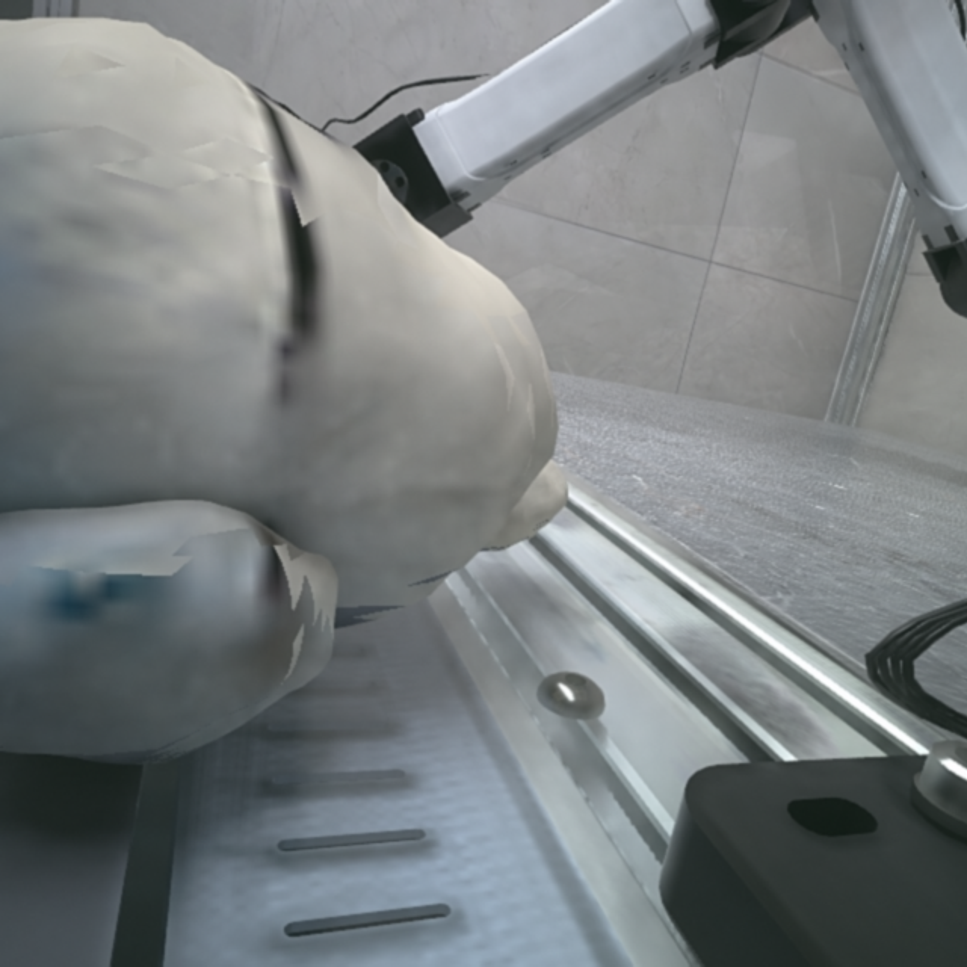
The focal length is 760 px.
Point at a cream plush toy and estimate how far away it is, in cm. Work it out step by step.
Position in the image: (227, 305)
Opposite edges: (169, 38), (169, 761)
Size in the image = 761 - 38 = 723 px
Real size ≈ 7.2 cm
Depth = focal length × real size / size in the image = 760 × 7.2 / 723 = 7.6 cm
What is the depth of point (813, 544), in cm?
27.4
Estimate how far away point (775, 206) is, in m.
1.02
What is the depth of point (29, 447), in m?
0.07
